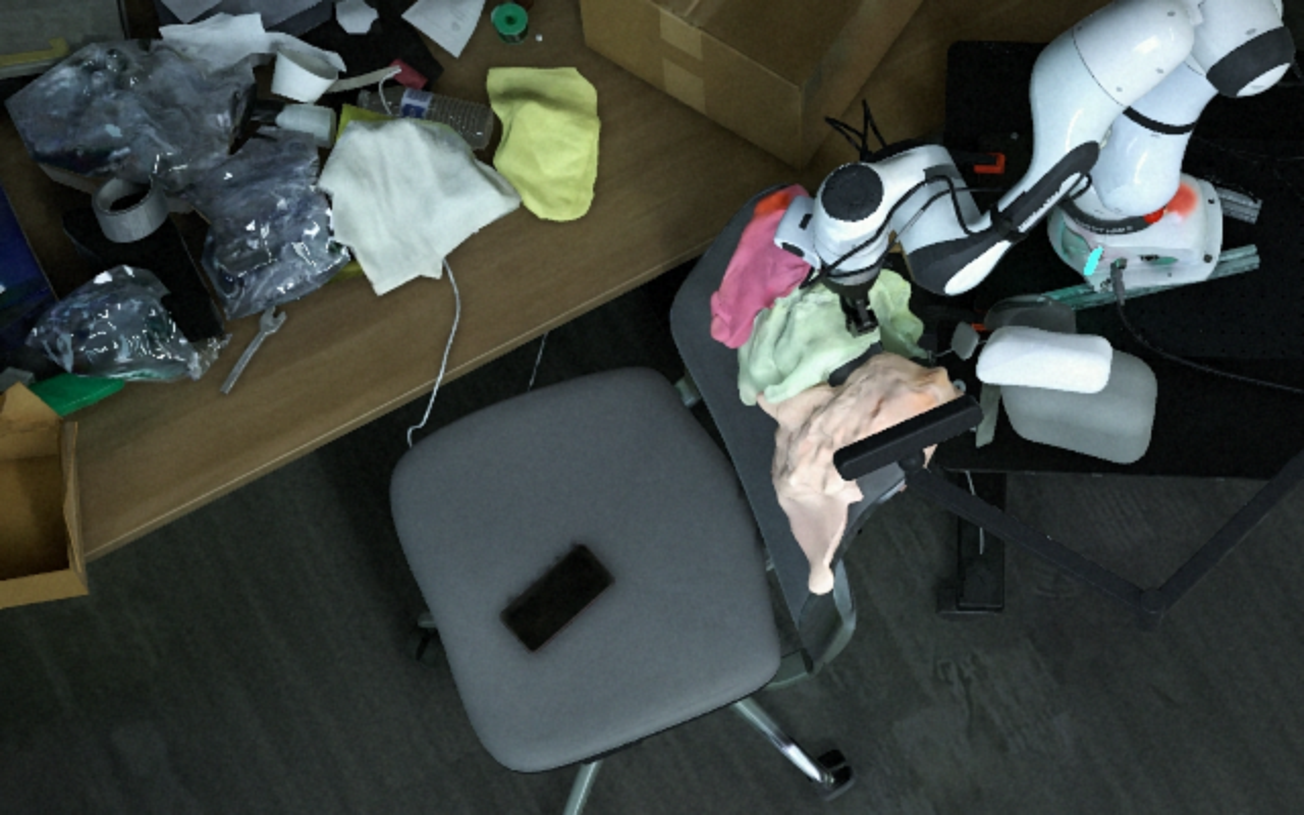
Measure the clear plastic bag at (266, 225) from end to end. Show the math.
Physical span ~ 21.2 cm
Endpoints: (240, 151), (293, 301)
Apparent span = sqrt((293 - 240)**2 + (301 - 151)**2) = 159 px
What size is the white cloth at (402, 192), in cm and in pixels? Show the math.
Physical span ~ 21.4 cm
Endpoints: (344, 128), (452, 248)
Apparent span = sqrt((452 - 344)**2 + (248 - 128)**2) = 161 px
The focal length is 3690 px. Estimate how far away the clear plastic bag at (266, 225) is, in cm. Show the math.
Distance = focal length * physical span / apparent span = 3690 * 21.2 / 159 = 492.0 cm
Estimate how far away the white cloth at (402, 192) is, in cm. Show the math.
Distance = focal length * physical span / apparent span = 3690 * 21.4 / 161 = 490.5 cm
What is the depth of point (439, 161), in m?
4.904
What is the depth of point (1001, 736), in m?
5.392
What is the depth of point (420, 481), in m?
4.982
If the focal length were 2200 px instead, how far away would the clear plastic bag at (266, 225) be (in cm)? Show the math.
Distance = focal length * physical span / apparent span = 2200 * 21.2 / 159 = 293.3 cm
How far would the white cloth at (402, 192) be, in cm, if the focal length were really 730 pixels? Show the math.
Distance = focal length * physical span / apparent span = 730 * 21.4 / 161 = 97.0 cm
